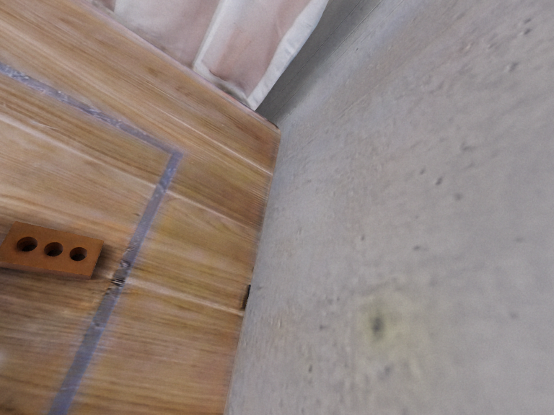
From the camera's point of view, which is nearer: the orange brown brick at pixel 9,249 or the surface at 209,62?
=> orange brown brick at pixel 9,249
From the camera's point of view, which is nearer: the surface at 153,362 or the surface at 530,55?
=> surface at 530,55
From the camera's point of view, which is nearer: the surface at 50,400 or the surface at 99,233?
=> surface at 50,400
How far from the camera would you say the surface at 181,213 is? In cm, please. Leave out the unit.
=> 50.8
For this image, determine the depth of the surface at 166,192. In cm, please. Leave out the unit.
=> 50.8
